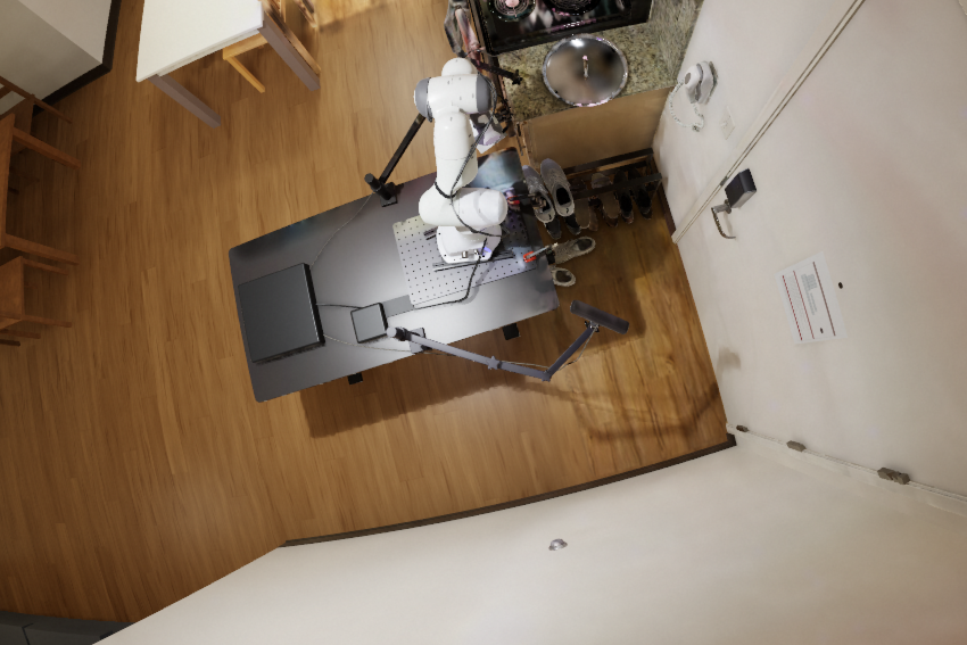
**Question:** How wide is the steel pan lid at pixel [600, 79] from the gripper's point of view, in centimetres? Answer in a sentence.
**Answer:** Width-wise, the steel pan lid at pixel [600, 79] comes in at 32 centimeters.

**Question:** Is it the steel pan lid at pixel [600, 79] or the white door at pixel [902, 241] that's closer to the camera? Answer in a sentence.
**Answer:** Weighing the steel pan lid at pixel [600, 79] against the white door at pixel [902, 241] for camera distance, the nearer is the white door.

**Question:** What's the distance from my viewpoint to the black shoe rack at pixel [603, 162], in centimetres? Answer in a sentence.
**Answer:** The depth at the black shoe rack at pixel [603, 162] is 257 centimeters.

